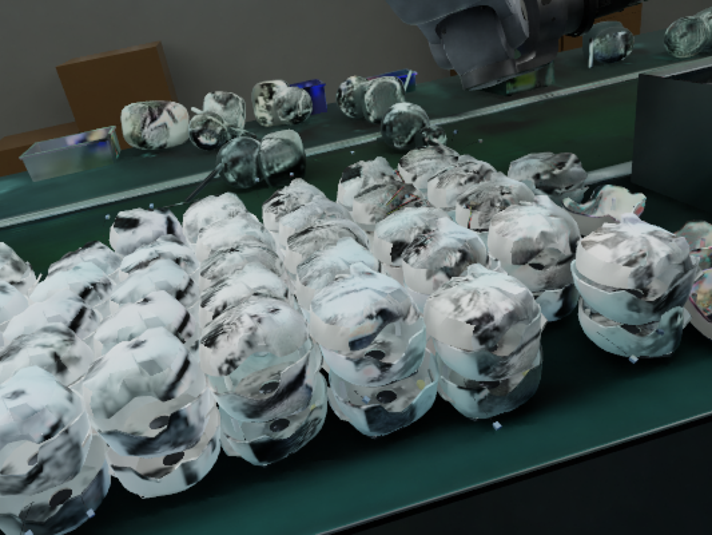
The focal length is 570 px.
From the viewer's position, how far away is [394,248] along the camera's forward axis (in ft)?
1.717

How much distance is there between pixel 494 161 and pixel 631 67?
676mm

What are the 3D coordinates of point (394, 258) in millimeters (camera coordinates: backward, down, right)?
(-526, -8, 35)

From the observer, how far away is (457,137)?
1.122m

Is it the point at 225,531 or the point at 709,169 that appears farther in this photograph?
the point at 709,169

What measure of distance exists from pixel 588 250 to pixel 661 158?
0.344 meters

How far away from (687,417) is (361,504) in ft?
0.794

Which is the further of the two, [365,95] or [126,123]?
[126,123]

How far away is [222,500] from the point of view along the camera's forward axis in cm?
41.0

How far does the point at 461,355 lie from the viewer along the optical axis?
0.408 m

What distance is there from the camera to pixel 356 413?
1.393 ft

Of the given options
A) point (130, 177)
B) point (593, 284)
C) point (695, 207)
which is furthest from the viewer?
point (130, 177)

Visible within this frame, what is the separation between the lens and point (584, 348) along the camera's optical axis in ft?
1.651

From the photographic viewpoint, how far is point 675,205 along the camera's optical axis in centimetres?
71.8

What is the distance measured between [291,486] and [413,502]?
9.0 centimetres

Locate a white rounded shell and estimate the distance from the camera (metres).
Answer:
(648, 254), 0.433 metres

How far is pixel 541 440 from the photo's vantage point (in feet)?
1.375

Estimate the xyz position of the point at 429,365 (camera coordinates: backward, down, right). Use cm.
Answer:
(-47.0, 8.1, 6.0)
